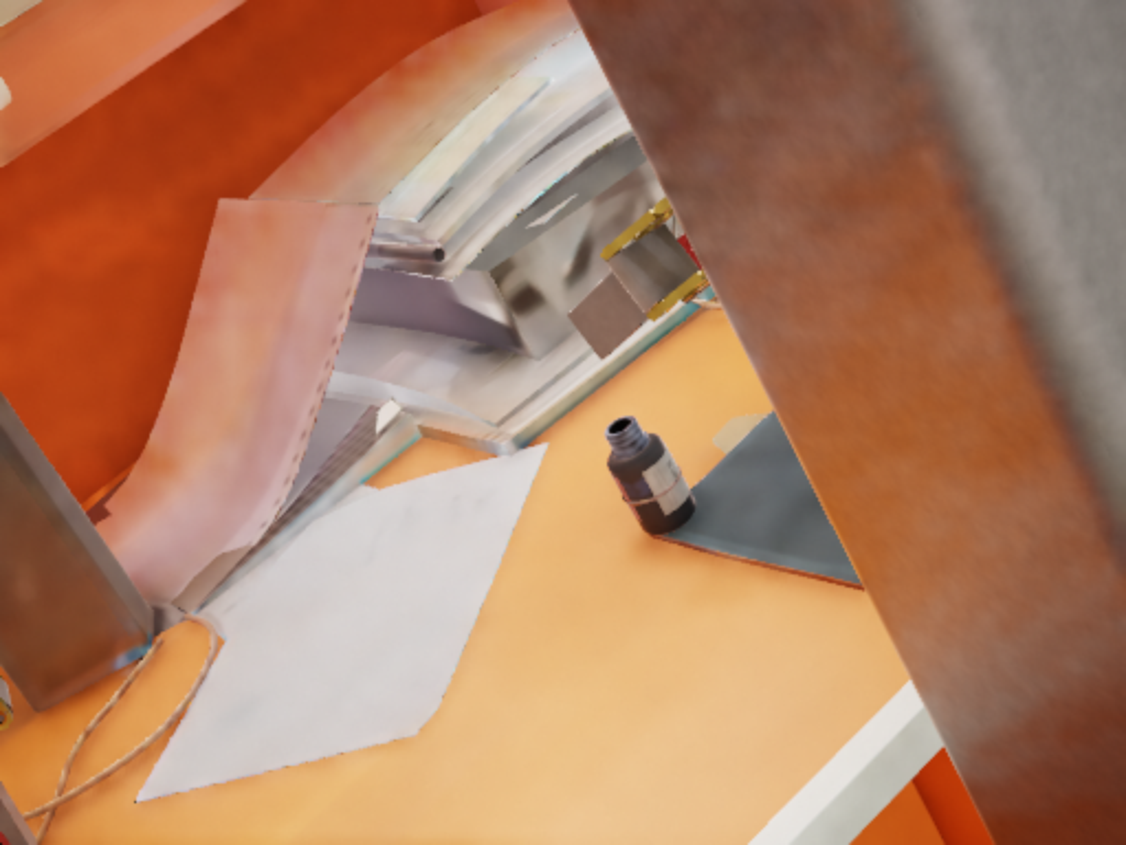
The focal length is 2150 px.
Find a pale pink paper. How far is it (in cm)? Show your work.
Pixel: (289, 353)
Edges: (154, 612), (309, 202)
Apparent size = √((309 − 154)² + (612 − 202)²) = 438 px
True size ≈ 23.6 cm
Distance = focal length × true size / apparent size = 2150 × 23.6 / 438 = 115.8 cm
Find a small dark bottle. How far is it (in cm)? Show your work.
Pixel: (665, 509)
Edges: (613, 420), (678, 527)
Apparent size = √((678 − 613)² + (527 − 420)²) = 125 px
True size ≈ 5.2 cm
Distance = focal length × true size / apparent size = 2150 × 5.2 / 125 = 89.4 cm
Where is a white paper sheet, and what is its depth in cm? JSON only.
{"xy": [348, 599], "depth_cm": 98.3}
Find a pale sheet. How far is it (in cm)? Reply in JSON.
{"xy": [227, 617], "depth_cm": 102.8}
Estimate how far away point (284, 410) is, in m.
1.113
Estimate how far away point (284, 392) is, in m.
1.119
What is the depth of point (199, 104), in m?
1.283
